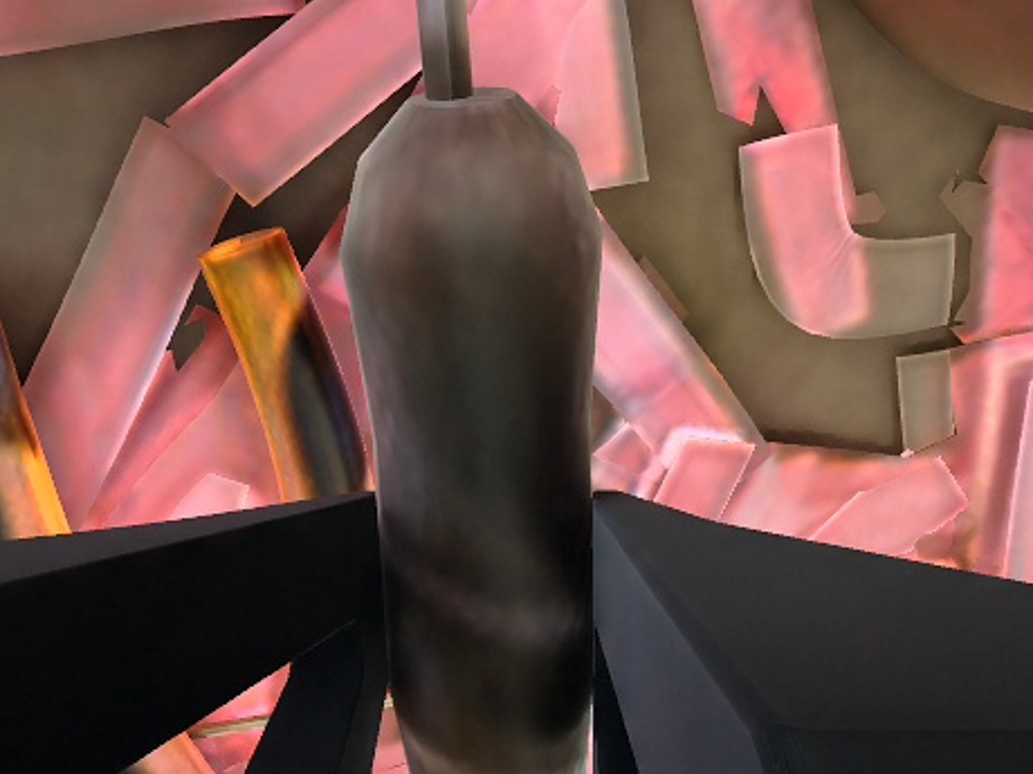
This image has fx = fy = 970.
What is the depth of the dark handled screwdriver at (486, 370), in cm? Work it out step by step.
True size ≈ 1.8 cm
Edge pixels: (362, 370), (592, 370)
Size in the image = 592 - 362 = 230 px
Depth = focal length · true size / size in the image = 970 · 1.8 / 230 = 7.6 cm
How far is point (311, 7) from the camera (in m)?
0.130
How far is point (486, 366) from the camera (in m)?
0.068
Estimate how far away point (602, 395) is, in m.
0.167
